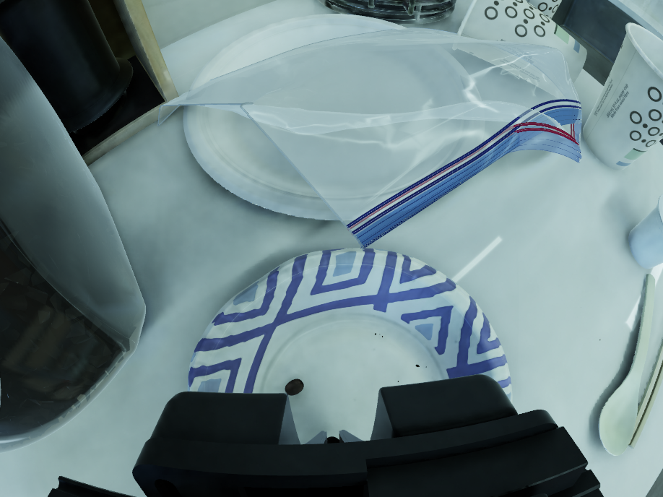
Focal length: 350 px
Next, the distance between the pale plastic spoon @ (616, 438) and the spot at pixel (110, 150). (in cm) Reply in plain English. approx 43.3 cm
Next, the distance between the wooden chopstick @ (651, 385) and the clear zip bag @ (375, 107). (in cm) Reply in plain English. approx 26.8 cm
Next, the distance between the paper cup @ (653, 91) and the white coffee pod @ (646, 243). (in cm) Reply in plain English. approx 11.3 cm
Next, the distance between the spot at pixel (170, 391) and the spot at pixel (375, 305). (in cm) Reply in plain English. approx 12.5 cm
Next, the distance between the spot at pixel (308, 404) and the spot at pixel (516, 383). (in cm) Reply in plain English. approx 12.0 cm
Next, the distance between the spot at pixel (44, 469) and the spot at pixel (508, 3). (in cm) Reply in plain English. approx 50.2 cm
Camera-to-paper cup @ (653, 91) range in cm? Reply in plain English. It's roughly 15.6 cm from the lens.
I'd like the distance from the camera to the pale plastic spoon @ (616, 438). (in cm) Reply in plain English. Around 14.9 cm.
